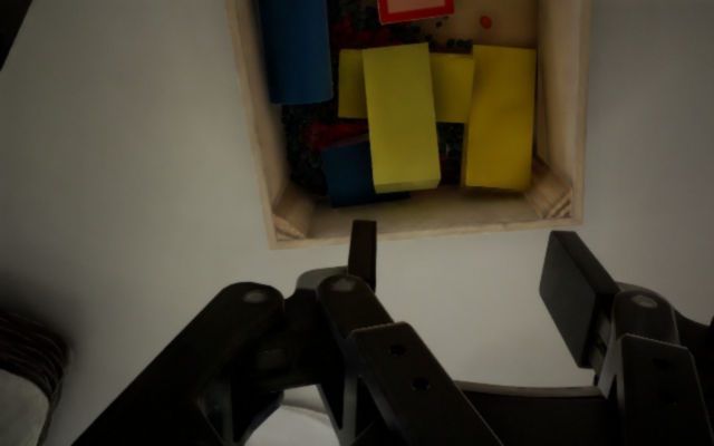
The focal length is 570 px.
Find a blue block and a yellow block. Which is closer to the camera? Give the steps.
Blue block: pixel (282, 31), depth ≈ 23.2 cm
Yellow block: pixel (503, 156), depth ≈ 25.6 cm
Compare the depths: 23.2 < 25.6
Answer: blue block
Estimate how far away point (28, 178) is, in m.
0.299
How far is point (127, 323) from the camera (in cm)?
33.0
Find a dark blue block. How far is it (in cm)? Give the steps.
Location: (348, 170)
Edge pixels: (356, 136), (371, 203)
Size in pixels = sqrt((371 - 356)^2 + (203 - 136)^2) = 69 px
True size ≈ 3.3 cm
Distance from the camera = focal length * true size / size in pixels = 570 * 3.3 / 69 = 27.3 cm
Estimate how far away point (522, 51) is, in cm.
25.7
